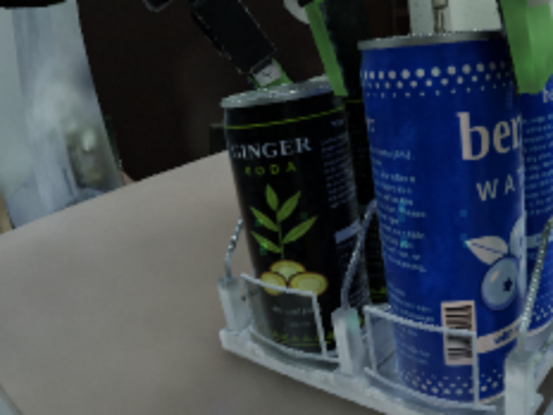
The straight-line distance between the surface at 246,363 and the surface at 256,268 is 5.9cm.
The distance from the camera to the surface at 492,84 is 14.9cm.
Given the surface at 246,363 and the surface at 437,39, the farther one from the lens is the surface at 246,363.
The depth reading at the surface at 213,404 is 23.9cm.
